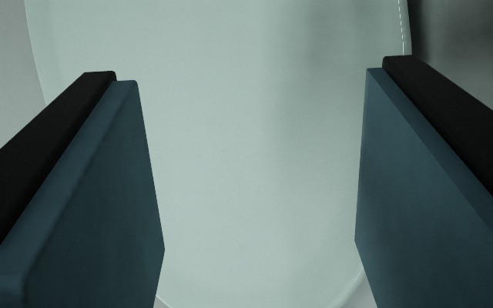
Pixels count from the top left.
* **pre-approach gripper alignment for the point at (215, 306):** 13 millimetres left, 127 millimetres down
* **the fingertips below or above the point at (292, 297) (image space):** above
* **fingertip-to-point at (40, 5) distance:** 243 millimetres
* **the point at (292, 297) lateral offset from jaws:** 17 millimetres right
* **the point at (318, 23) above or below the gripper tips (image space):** above
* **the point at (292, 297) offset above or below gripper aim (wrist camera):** 92 millimetres down
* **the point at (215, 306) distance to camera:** 214 millimetres
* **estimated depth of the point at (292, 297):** 172 millimetres
